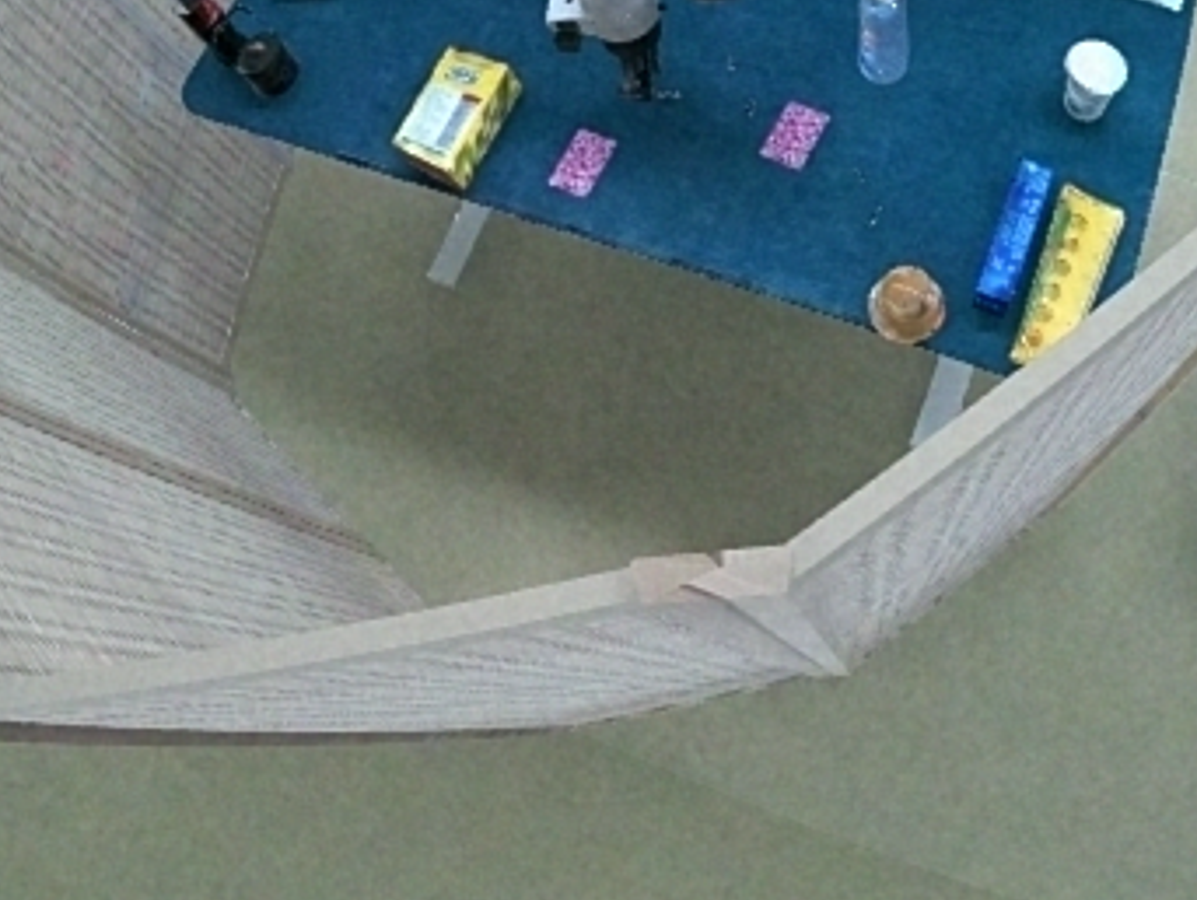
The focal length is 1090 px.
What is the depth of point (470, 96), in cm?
139.5
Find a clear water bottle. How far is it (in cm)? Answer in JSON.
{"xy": [890, 19], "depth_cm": 123.8}
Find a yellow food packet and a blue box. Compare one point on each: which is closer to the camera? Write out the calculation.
Yellow food packet: pixel (435, 124), depth: about 139.0 cm
Blue box: pixel (1023, 187), depth: about 124.4 cm
Compare the depths: 124.4 < 139.0
Answer: blue box
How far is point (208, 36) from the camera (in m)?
1.480
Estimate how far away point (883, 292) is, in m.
1.234
